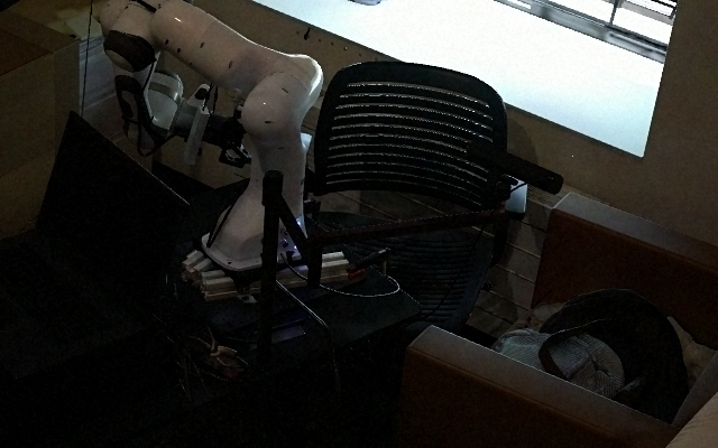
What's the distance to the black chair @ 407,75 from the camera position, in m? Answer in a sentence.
The distance between the lens and the black chair @ 407,75 is 3.93 metres.
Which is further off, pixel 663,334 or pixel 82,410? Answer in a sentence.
Between pixel 663,334 and pixel 82,410, the greater distance from the camera belongs to pixel 663,334.
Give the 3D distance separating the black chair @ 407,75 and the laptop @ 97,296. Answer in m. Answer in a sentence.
Taking depth into account, the black chair @ 407,75 and the laptop @ 97,296 are 1.18 metres apart.
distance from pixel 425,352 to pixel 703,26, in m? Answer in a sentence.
The distance separating pixel 425,352 and pixel 703,26 is roughly 1.01 metres.
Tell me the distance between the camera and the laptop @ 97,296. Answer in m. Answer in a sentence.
The range from the camera to the laptop @ 97,296 is 3.06 metres.
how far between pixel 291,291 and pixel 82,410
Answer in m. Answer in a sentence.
The distance separating pixel 291,291 and pixel 82,410 is roughly 0.57 metres.
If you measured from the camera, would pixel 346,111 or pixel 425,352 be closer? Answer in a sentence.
Between pixel 346,111 and pixel 425,352, the one that comes first in depth is pixel 425,352.
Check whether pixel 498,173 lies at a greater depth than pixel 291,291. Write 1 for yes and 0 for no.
1
